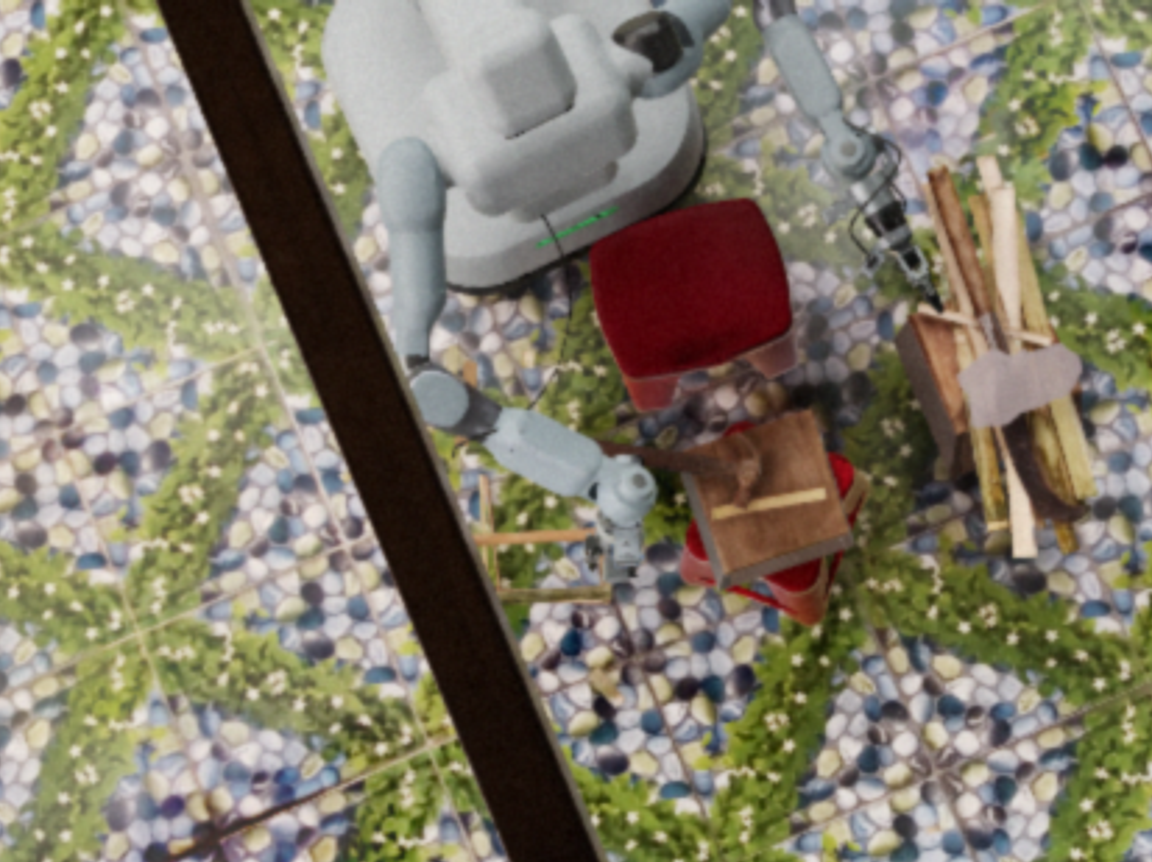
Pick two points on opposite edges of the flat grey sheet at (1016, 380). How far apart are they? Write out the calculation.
Real span ~ 19.4 cm
Endpoints: (968, 397), (1079, 360)
Apparent span = sqrt((1079 - 968)**2 + (397 - 360)**2) = 117 px
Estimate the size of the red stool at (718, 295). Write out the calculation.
Real span ~ 32.8 cm
Endpoints: (602, 329), (786, 276)
Apparent span = sqrt((786 - 602)**2 + (329 - 276)**2) = 191 px
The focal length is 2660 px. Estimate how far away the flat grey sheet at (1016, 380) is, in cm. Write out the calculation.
Distance = focal length * real span / apparent span = 2660 * 19.4 / 117 = 441.1 cm
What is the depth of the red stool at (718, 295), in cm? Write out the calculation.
Distance = focal length * real span / apparent span = 2660 * 32.8 / 191 = 456.8 cm
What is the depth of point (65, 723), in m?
4.857
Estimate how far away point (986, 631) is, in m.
4.718
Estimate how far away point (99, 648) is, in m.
4.873
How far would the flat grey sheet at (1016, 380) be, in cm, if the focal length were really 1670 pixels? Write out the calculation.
Distance = focal length * real span / apparent span = 1670 * 19.4 / 117 = 276.9 cm
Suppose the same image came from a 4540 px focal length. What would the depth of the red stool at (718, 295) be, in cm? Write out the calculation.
Distance = focal length * real span / apparent span = 4540 * 32.8 / 191 = 779.6 cm
